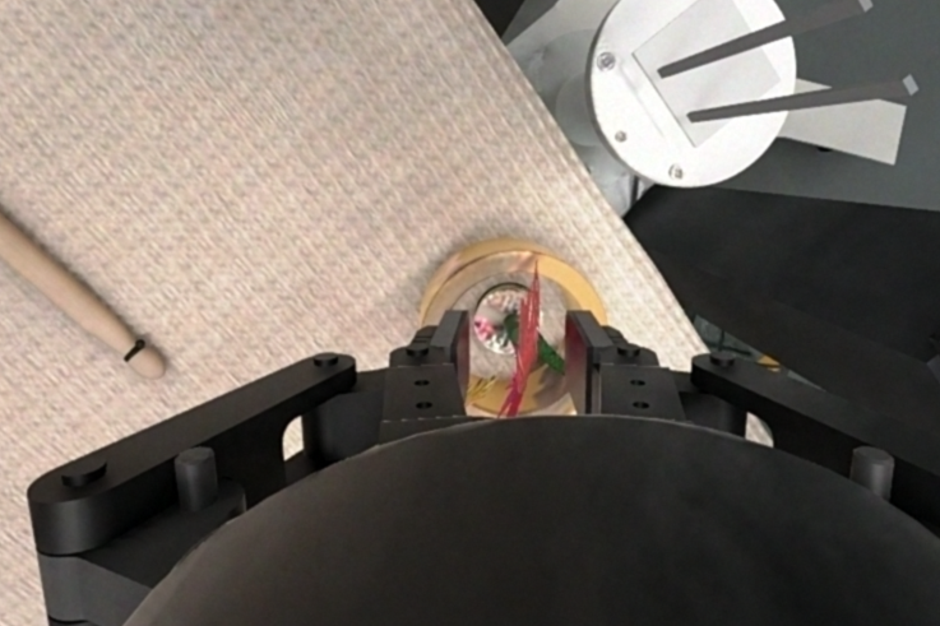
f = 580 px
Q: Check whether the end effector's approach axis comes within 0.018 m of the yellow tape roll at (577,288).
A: No.
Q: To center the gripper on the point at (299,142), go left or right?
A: Left.
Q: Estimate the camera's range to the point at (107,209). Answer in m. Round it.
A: About 0.30 m.
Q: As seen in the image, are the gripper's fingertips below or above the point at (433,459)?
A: Above.
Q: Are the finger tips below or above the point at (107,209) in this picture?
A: Below.
